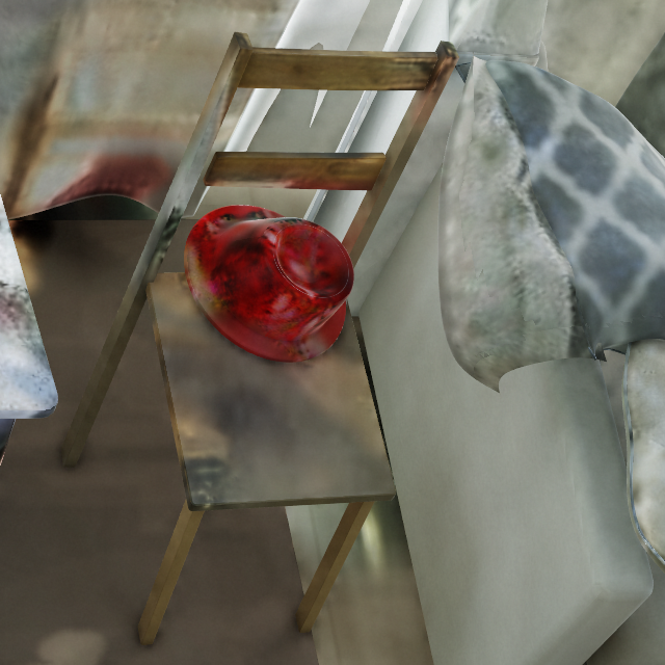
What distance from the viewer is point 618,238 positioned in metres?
2.319

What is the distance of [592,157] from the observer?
238.2cm

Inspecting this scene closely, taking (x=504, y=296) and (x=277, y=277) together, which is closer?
(x=504, y=296)

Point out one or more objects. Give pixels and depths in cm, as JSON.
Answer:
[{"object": "wooden chair", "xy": [298, 426], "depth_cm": 251.6}, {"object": "red hat", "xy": [289, 275], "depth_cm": 252.0}, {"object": "gray patterned pillow", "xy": [572, 224], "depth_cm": 232.0}]

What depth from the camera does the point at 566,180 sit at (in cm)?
235.4

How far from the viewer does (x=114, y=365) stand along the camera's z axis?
2.664m

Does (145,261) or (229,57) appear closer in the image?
(229,57)

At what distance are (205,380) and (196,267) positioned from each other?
161mm

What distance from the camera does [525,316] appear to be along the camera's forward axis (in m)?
2.269

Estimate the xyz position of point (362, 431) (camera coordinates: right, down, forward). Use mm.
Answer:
(37, 123, 2540)

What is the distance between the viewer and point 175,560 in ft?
8.315

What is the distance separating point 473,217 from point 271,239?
0.306 metres

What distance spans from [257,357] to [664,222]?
53.8cm

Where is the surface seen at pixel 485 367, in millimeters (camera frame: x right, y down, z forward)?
(173, 39, 2315)

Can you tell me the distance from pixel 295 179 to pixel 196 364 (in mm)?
258

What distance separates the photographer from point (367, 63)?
7.894ft

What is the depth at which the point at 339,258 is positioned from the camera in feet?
8.337

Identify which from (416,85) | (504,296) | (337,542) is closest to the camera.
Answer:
(504,296)
